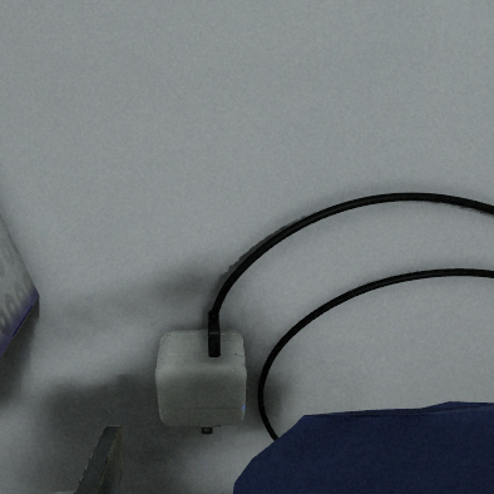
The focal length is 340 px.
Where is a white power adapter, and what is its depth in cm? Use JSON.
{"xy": [207, 390], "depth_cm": 16.7}
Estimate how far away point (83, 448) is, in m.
0.232
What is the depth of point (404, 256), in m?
0.169
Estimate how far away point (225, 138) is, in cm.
14.1
